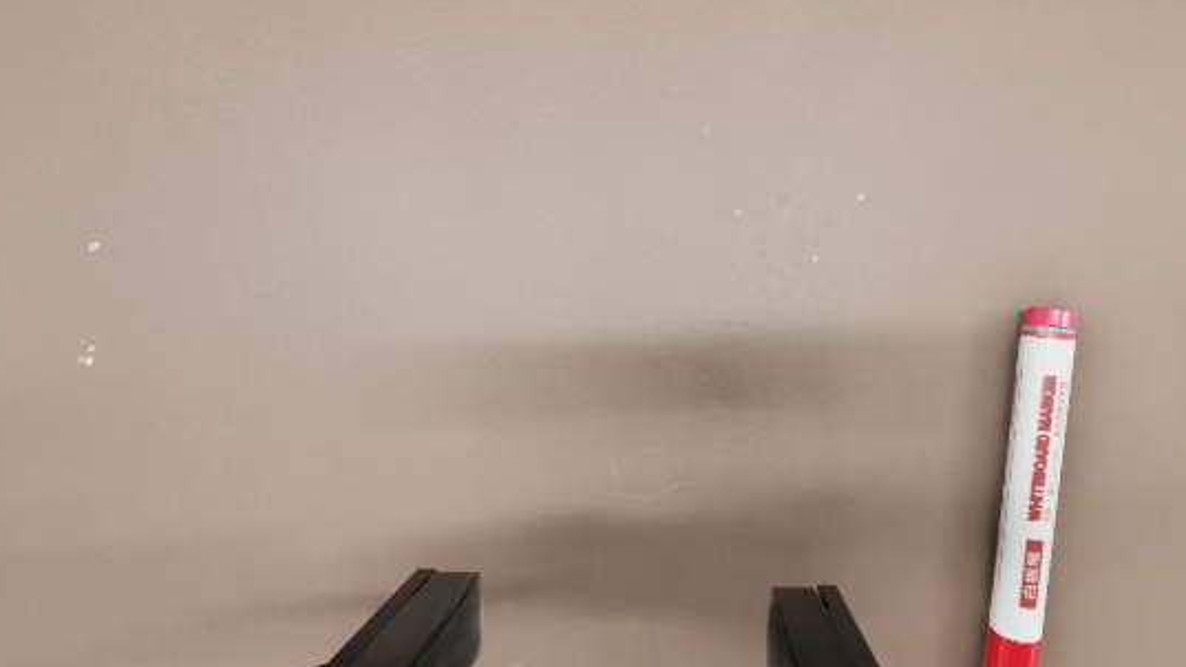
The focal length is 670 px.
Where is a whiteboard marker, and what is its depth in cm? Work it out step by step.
Location: (1025, 601)
Opposite edges: (1013, 640), (1051, 309)
Apparent size = √((1051 − 1013)² + (640 − 309)²) = 333 px
Real size ≈ 11.3 cm
Depth = focal length × real size / apparent size = 670 × 11.3 / 333 = 22.7 cm
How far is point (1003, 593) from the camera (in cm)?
23.1
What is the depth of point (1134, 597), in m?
0.24
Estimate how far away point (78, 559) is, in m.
0.24
